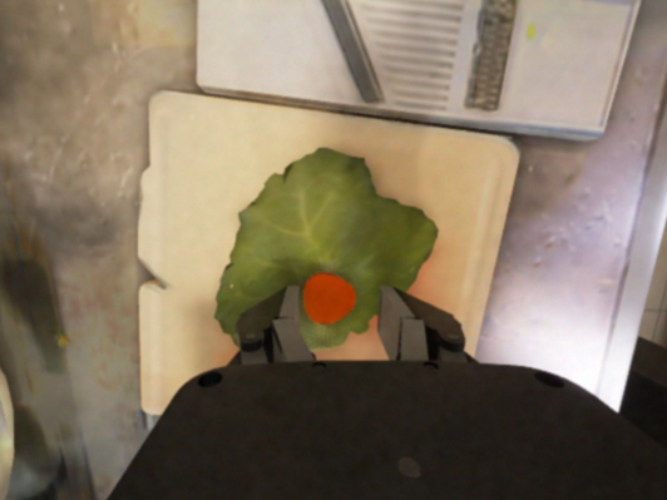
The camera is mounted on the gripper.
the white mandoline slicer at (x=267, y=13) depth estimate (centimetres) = 14.1
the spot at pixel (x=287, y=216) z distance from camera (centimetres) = 15.8
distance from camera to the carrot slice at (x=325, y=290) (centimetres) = 16.2
